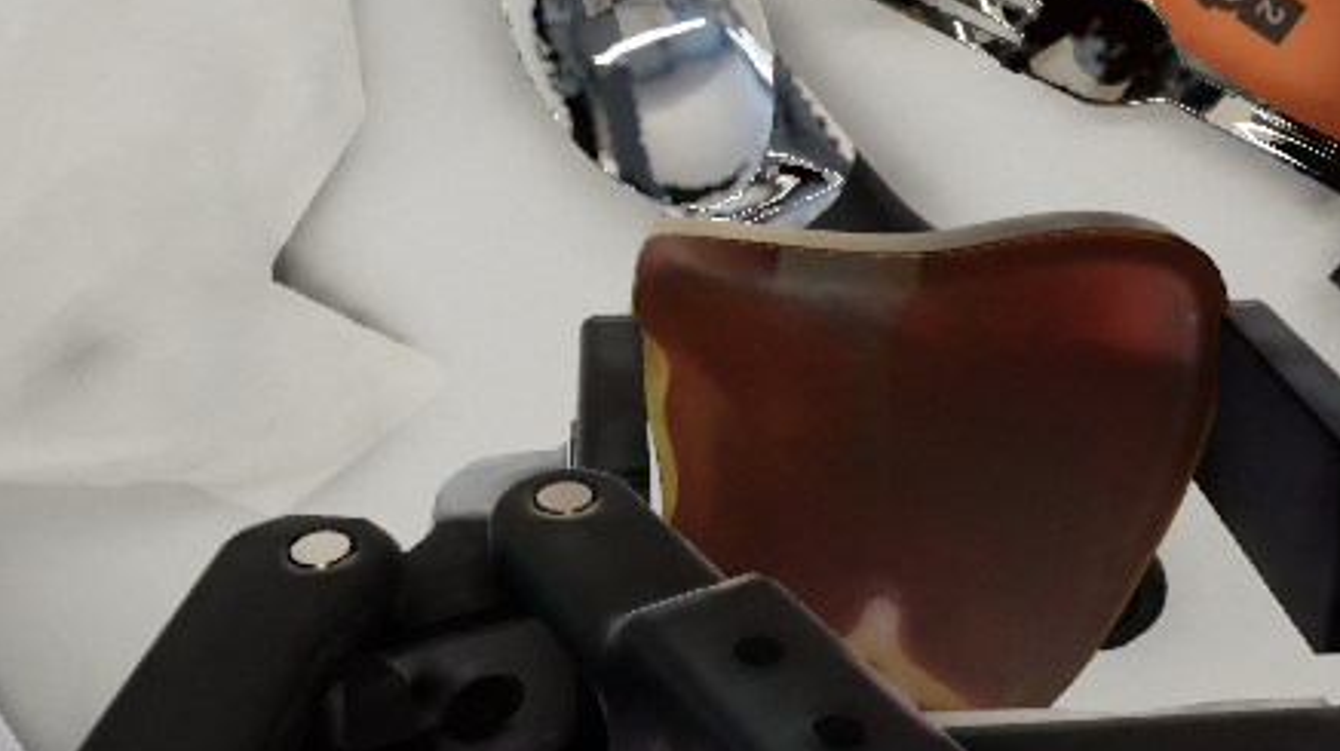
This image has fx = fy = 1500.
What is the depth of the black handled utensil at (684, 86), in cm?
25.3
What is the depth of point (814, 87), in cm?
27.2
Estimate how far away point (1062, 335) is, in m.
0.16
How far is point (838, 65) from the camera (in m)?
0.27
